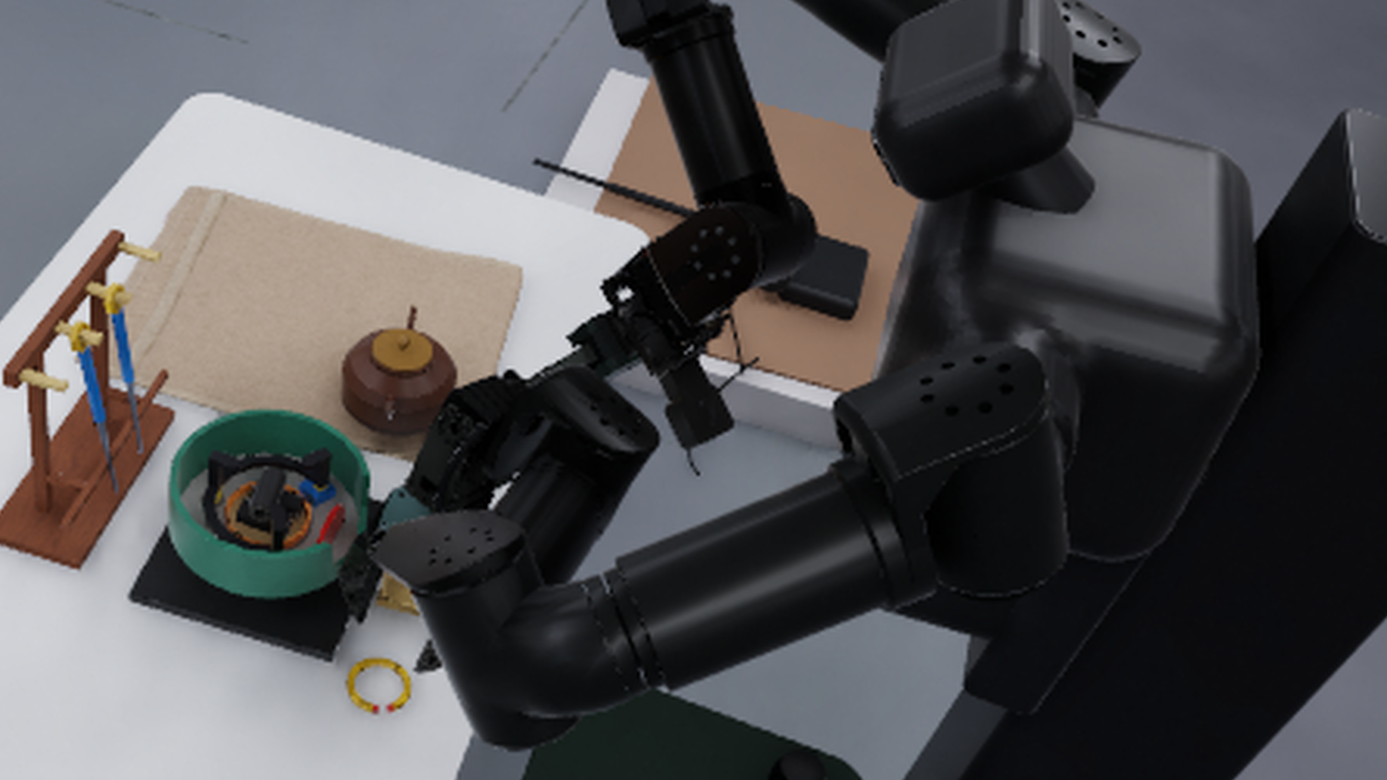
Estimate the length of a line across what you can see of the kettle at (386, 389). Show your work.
Real size ~ 11.6 cm
Edges: (351, 416), (444, 348)
Size in the image = sqrt((444 - 351)**2 + (416 - 348)**2) = 115 px
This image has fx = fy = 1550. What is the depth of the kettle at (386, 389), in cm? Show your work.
Depth = focal length * real size / size in the image = 1550 * 11.6 / 115 = 156.3 cm
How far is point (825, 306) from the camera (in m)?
2.894
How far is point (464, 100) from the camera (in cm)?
339.7
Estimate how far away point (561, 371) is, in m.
1.158
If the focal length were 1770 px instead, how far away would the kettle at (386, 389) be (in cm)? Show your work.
Depth = focal length * real size / size in the image = 1770 * 11.6 / 115 = 178.5 cm
